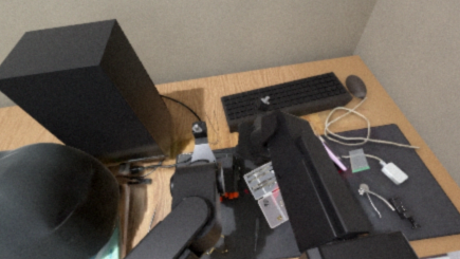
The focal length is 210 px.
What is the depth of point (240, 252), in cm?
43.3
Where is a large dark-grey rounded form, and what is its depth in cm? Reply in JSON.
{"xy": [48, 188], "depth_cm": 32.2}
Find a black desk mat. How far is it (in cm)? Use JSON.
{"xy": [428, 214], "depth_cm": 44.7}
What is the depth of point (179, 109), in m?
0.669
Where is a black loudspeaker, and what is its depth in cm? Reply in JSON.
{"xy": [69, 90], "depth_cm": 35.7}
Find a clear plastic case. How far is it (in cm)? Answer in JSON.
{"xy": [272, 198], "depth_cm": 48.8}
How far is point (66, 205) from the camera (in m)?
0.338
